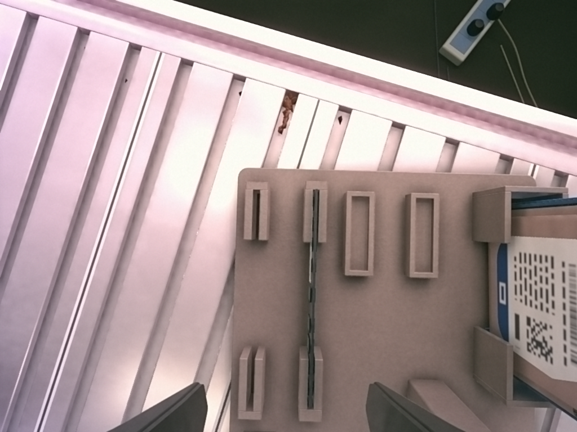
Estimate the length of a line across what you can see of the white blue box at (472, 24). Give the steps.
Actual span: about 7.6 cm
Endpoints: (464, 17), (484, 34)
Span in pixels = sqrt((484 - 464)^2 + (34 - 17)^2) = 26 px
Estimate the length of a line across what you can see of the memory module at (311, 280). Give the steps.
Actual span: about 13.4 cm
Endpoints: (309, 405), (314, 190)
Span in pixels = sqrt((314 - 309)^2 + (405 - 190)^2) = 215 px
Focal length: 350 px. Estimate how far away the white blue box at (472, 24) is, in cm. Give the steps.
Depth = focal length * actual span / span in pixels = 350 * 7.6 / 26 = 102.3 cm
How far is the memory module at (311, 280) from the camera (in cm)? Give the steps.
Depth = focal length * actual span / span in pixels = 350 * 13.4 / 215 = 21.8 cm
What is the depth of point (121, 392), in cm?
24.9
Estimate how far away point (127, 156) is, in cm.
25.4
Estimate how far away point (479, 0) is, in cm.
102.2
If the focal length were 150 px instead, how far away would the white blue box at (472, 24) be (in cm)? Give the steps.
Depth = focal length * actual span / span in pixels = 150 * 7.6 / 26 = 43.8 cm
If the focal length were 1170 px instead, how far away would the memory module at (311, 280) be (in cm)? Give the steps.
Depth = focal length * actual span / span in pixels = 1170 * 13.4 / 215 = 72.9 cm
